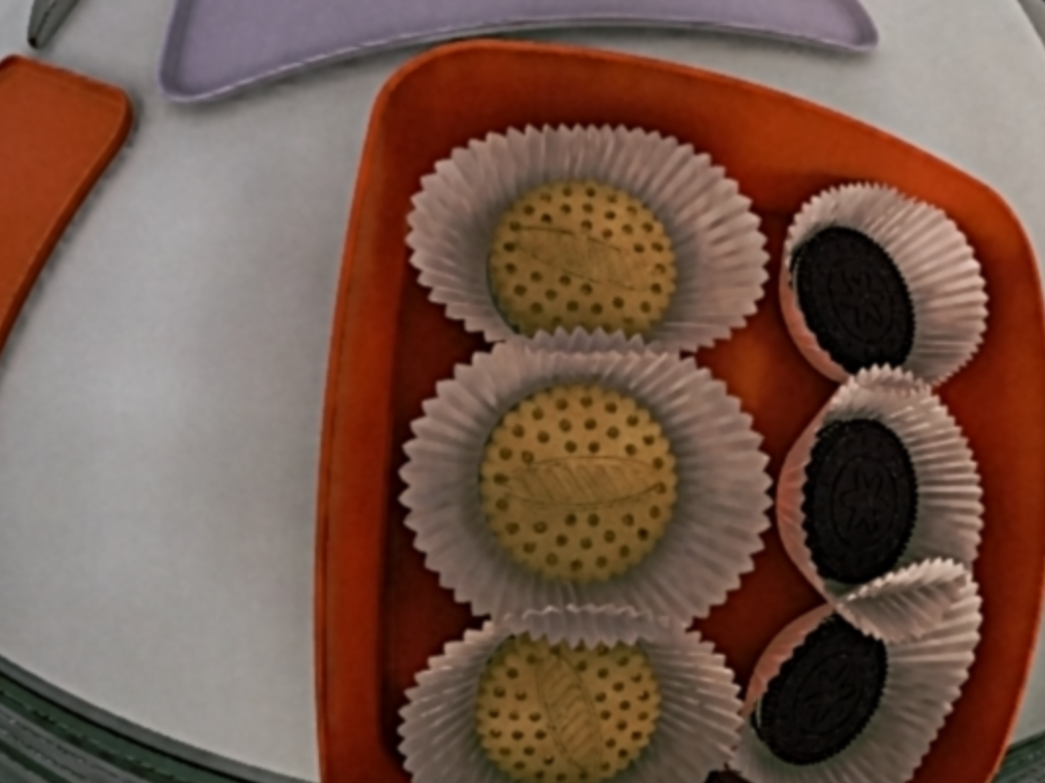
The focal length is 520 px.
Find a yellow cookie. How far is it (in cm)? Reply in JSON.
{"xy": [597, 520], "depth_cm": 12.2}
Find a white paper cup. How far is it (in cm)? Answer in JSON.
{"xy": [723, 237], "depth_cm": 11.4}
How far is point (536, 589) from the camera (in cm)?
12.2
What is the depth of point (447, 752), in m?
0.115
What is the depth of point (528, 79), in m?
0.096
